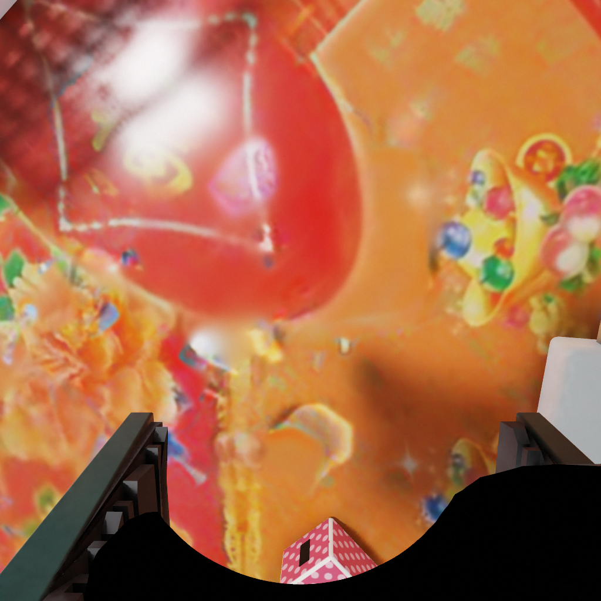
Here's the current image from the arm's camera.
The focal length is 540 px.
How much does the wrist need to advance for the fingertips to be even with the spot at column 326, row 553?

about 90mm

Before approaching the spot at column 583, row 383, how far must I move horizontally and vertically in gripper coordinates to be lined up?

95mm right; 21mm down

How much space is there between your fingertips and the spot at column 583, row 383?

about 134mm

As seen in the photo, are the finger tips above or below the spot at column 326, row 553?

above

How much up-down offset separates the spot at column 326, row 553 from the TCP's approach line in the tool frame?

91mm down

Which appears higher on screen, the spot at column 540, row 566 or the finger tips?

the finger tips

